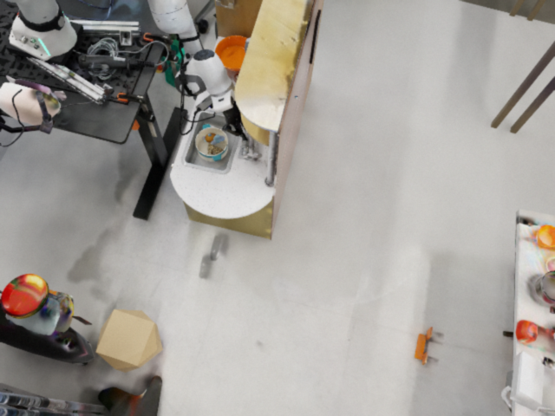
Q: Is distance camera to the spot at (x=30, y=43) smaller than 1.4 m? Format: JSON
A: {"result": false}
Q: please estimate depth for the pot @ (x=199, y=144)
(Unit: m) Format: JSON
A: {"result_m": 2.08}
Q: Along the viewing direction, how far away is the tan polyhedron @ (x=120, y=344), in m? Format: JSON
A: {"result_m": 2.11}
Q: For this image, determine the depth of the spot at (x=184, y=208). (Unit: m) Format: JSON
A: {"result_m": 2.53}
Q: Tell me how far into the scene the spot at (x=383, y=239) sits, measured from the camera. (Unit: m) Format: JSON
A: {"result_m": 2.51}
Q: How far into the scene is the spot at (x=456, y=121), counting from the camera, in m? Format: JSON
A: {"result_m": 2.76}
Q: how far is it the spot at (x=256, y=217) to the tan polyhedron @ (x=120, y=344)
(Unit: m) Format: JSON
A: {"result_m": 0.74}
